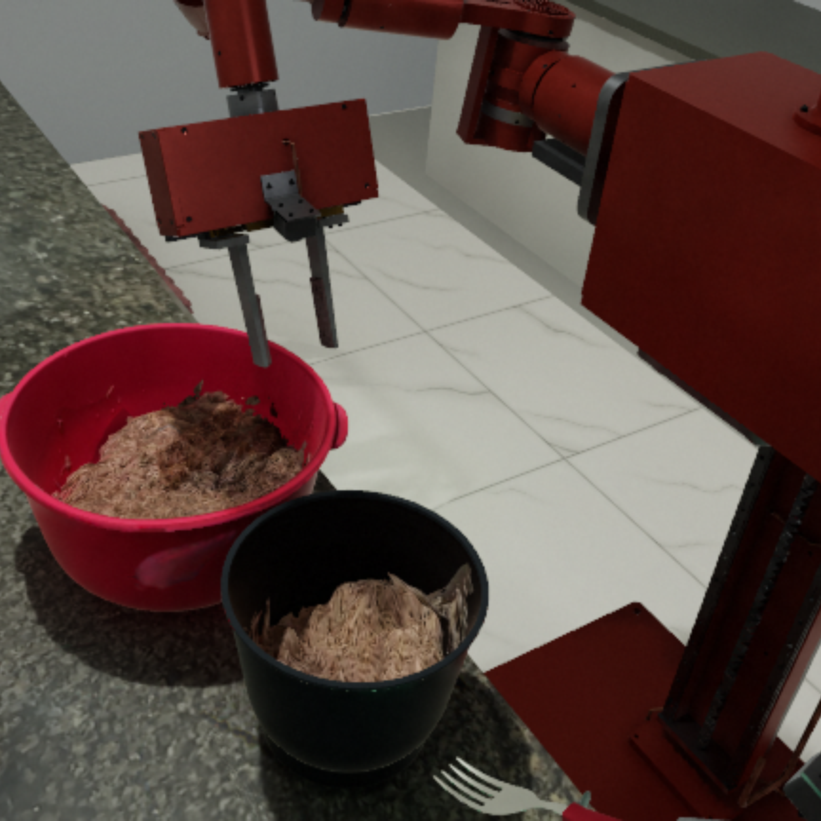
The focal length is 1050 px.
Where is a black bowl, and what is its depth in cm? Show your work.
Pixel: (293, 540)
Edge pixels: (279, 760), (396, 496)
Span in the image = √((396 - 279)² + (760 - 496)²) = 289 px
True span ≈ 22.9 cm
Depth = focal length · true span / span in the image = 1050 · 22.9 / 289 = 83.2 cm
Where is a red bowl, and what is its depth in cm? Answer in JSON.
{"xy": [75, 390], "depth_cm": 102.7}
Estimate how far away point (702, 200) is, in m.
0.847
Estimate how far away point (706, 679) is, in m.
1.446
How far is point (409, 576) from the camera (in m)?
0.887
